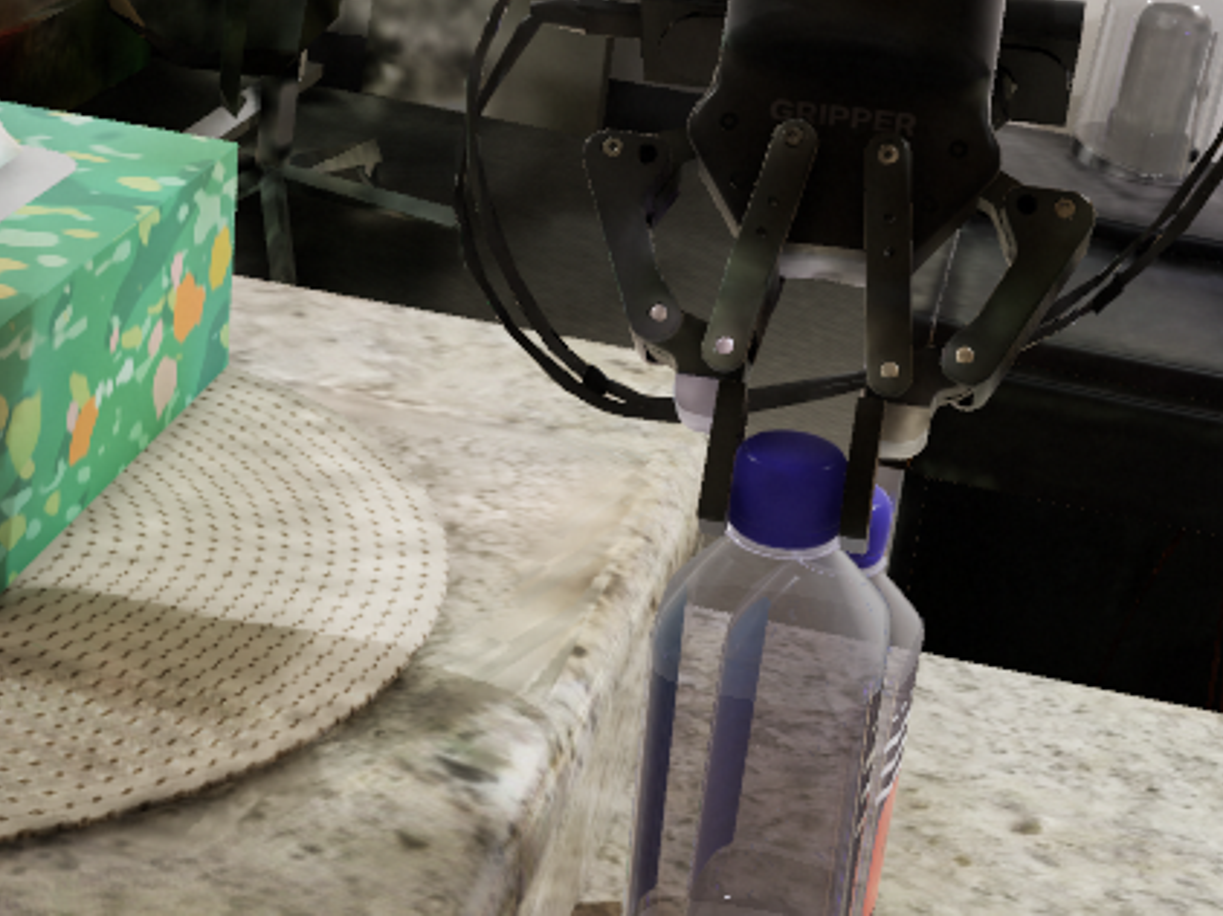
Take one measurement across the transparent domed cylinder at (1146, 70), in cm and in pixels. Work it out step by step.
True span: about 10.9 cm
Opposite edges: (1093, 57), (1222, 89)
Apparent span = sqrt((1222 - 1093)^2 + (89 - 57)^2) = 133 px
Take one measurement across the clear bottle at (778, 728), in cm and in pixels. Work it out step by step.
True span: about 6.2 cm
Opposite edges: (640, 715), (877, 738)
Apparent span = sqrt((877 - 640)^2 + (738 - 715)^2) = 238 px
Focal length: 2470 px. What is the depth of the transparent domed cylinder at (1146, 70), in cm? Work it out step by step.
Distance from the camera = focal length * true span / apparent span = 2470 * 10.9 / 133 = 202.4 cm
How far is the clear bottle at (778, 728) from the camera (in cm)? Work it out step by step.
Distance from the camera = focal length * true span / apparent span = 2470 * 6.2 / 238 = 64.3 cm
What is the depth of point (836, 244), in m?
0.64
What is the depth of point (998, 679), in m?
1.08
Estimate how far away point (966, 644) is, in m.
2.30
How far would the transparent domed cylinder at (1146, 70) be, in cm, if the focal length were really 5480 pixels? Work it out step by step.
Distance from the camera = focal length * true span / apparent span = 5480 * 10.9 / 133 = 449.1 cm
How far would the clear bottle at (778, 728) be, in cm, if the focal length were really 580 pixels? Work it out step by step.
Distance from the camera = focal length * true span / apparent span = 580 * 6.2 / 238 = 15.1 cm
